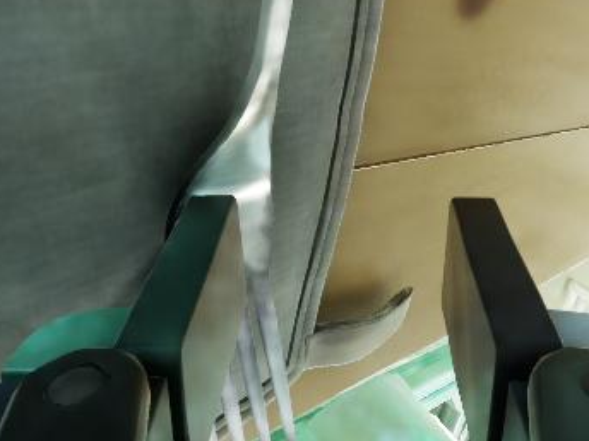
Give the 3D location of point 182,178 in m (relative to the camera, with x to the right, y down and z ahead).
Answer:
(-0.018, -0.007, 0.104)

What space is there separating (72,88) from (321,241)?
6.7 centimetres

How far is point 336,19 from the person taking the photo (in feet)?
0.362

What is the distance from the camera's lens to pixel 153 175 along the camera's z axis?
100 mm

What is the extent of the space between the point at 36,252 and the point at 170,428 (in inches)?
1.49

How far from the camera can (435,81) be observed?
0.153 meters

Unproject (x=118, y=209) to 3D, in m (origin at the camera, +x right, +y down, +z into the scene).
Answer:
(-0.027, -0.002, 0.098)

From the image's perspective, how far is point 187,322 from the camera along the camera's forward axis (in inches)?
2.75

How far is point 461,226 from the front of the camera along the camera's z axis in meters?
0.086

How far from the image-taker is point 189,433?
72 millimetres

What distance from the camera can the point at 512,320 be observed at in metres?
0.067

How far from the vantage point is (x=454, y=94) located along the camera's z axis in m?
0.162
